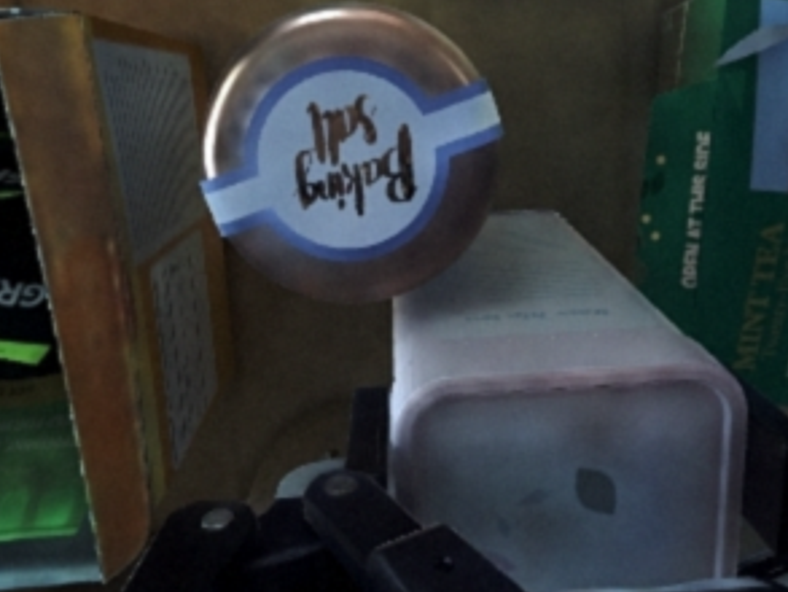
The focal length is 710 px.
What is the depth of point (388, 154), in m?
0.147
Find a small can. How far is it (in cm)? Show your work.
Position in the image: (353, 157)
Edge pixels: (333, 261), (368, 59)
Apparent size = √((368 − 333)² + (261 − 59)²) = 205 px
Physical size ≈ 4.2 cm
Depth = focal length × physical size / apparent size = 710 × 4.2 / 205 = 14.5 cm
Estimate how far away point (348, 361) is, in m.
0.304
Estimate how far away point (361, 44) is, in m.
0.143
